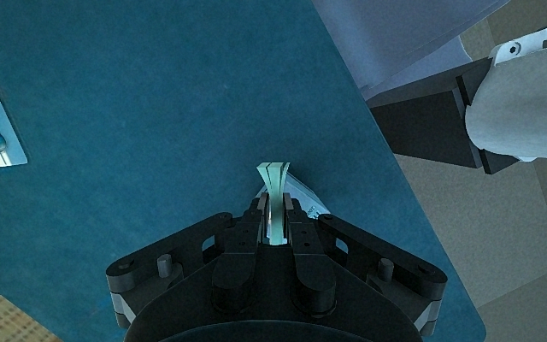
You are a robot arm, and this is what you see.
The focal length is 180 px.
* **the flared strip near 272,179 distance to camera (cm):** 13.7
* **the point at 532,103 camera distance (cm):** 20.8
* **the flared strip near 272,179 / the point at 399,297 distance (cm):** 9.5
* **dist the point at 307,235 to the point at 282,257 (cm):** 1.5
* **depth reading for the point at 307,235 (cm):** 8.0
